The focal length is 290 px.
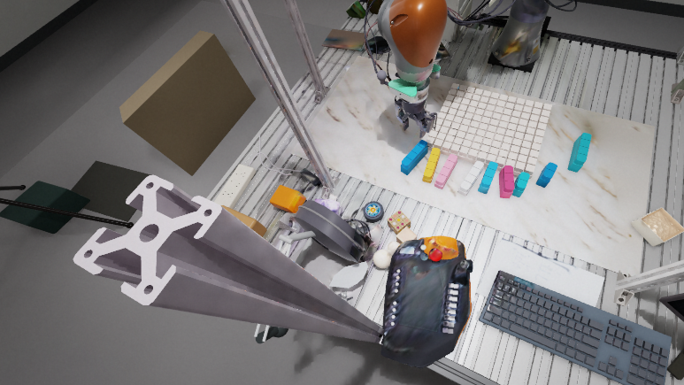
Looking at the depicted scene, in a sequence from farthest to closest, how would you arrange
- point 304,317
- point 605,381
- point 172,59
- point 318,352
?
1. point 172,59
2. point 318,352
3. point 605,381
4. point 304,317

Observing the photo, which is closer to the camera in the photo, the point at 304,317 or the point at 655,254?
the point at 304,317

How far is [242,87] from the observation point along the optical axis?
7.881ft

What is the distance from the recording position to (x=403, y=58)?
695 mm

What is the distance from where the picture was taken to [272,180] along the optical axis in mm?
1146

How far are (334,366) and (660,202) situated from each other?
1508mm

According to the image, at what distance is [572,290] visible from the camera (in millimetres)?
709

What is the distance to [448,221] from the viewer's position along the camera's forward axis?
899 mm

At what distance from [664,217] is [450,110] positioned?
74.9cm

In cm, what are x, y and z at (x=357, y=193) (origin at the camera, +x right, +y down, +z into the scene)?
(7.0, 0.7, 103.0)

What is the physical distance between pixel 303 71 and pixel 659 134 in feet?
7.816

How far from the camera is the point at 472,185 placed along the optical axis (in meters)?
0.916

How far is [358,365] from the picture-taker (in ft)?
4.600

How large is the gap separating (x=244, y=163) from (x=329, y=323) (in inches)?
40.80

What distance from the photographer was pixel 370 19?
1.512 meters

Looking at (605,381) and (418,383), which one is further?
(418,383)

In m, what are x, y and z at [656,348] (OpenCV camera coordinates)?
(0.784, 0.388, 0.576)
